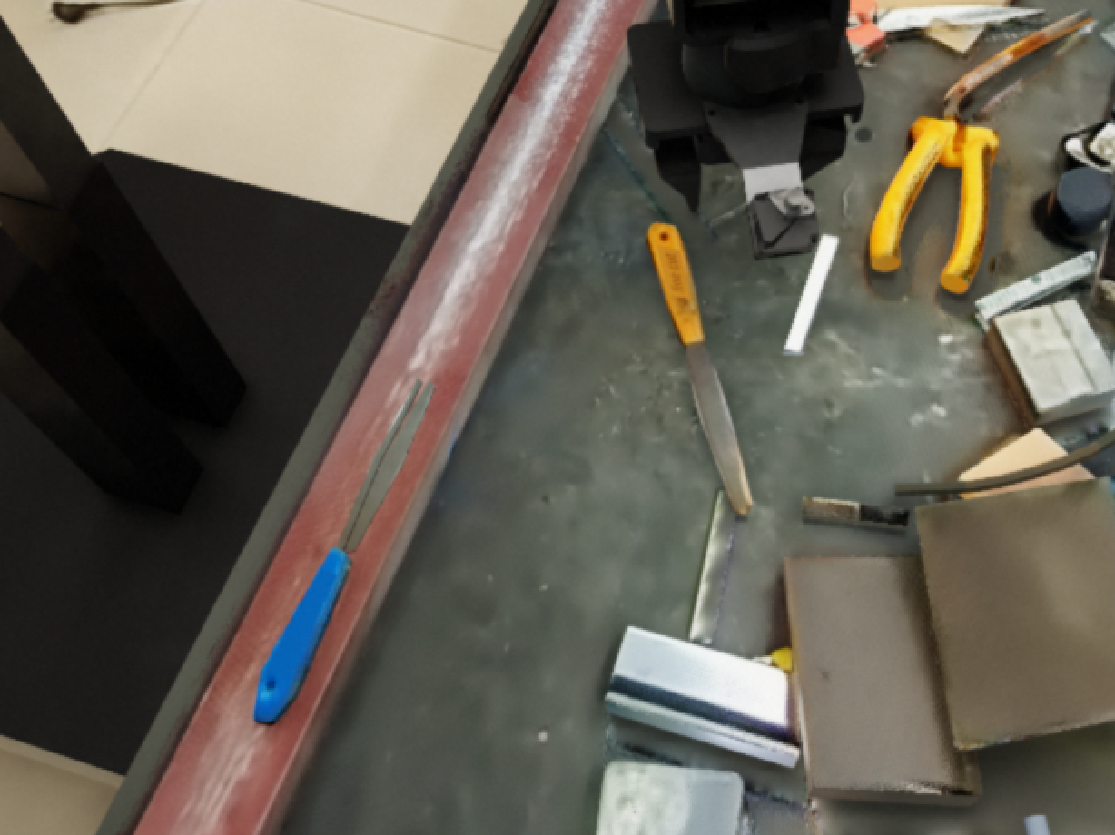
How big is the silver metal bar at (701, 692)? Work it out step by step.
Actual size ≈ 8.9 cm
Endpoints: (615, 667), (798, 721)
Size in pixels = √((798 − 615)² + (721 − 667)²) = 191 px
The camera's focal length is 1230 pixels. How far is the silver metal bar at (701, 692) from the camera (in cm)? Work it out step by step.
Depth = focal length × actual size / size in pixels = 1230 × 8.9 / 191 = 57.3 cm
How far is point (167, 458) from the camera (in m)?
1.114
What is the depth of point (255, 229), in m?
1.312
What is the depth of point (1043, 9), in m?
0.789
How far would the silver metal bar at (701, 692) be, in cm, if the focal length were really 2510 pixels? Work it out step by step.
Depth = focal length × actual size / size in pixels = 2510 × 8.9 / 191 = 117.0 cm
